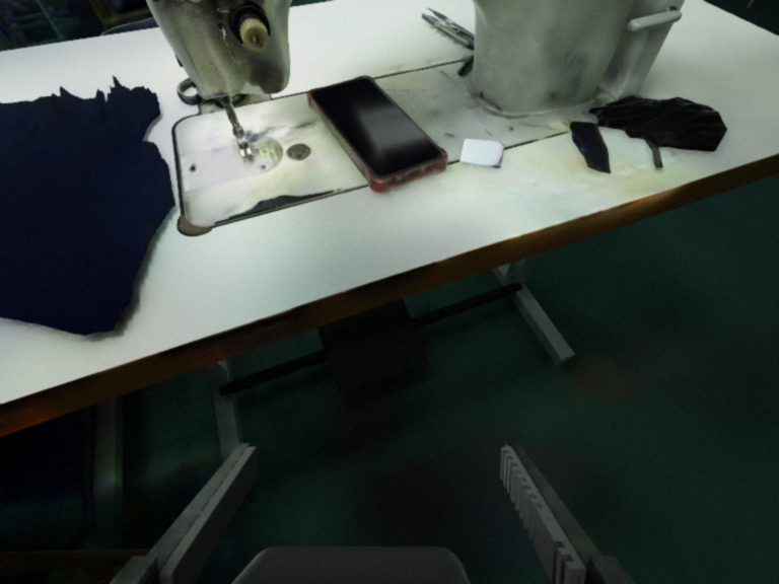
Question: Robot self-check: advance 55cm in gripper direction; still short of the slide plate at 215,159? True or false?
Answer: False.

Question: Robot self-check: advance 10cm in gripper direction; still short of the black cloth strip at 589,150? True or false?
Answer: True.

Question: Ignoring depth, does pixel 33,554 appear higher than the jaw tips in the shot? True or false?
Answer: False.

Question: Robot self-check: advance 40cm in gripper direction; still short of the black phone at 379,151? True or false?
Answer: False.

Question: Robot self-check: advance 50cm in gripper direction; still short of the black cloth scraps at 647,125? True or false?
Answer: False.

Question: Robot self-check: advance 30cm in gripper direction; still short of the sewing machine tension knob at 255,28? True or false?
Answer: False.

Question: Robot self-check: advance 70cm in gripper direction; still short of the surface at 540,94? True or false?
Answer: False.

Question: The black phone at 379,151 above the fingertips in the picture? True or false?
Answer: True.

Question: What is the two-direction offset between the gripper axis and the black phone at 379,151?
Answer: Left: 0.6cm and up: 17.2cm.

